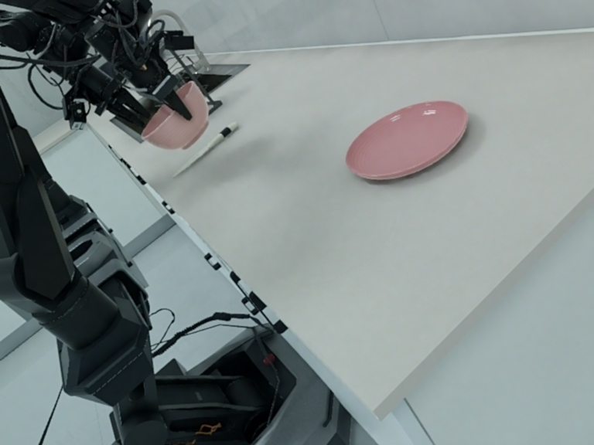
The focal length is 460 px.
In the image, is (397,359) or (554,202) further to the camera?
(554,202)

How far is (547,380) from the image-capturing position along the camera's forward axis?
1.884 feet

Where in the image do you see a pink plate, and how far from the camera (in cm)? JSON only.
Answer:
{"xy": [431, 134], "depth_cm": 64.2}

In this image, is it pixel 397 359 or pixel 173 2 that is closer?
pixel 397 359

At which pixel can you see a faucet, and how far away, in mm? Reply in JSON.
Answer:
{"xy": [208, 66], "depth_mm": 1790}

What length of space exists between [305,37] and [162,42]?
15.63 inches

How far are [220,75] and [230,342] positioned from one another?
0.927m

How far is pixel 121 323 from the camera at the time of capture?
615 mm

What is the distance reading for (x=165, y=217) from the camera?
9.303 ft

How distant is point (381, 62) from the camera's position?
37.82 inches

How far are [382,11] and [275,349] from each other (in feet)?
2.916

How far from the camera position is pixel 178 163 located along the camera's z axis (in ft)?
3.619

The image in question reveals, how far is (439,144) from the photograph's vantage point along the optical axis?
0.613 m

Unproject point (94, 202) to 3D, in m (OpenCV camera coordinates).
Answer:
(-1.126, -0.114, 2.552)

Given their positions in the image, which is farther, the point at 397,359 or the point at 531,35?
the point at 531,35

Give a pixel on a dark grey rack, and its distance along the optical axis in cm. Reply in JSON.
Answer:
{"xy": [219, 103], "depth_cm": 130.8}

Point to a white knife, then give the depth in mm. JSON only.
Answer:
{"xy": [226, 132], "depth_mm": 1069}

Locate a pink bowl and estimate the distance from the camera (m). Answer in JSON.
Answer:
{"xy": [167, 122], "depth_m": 0.825}

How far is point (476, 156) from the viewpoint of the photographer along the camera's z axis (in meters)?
0.564

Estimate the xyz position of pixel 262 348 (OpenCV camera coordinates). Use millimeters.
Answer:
(-96, 349, 1272)

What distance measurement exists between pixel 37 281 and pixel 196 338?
1.430 meters

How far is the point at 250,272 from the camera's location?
60.8cm
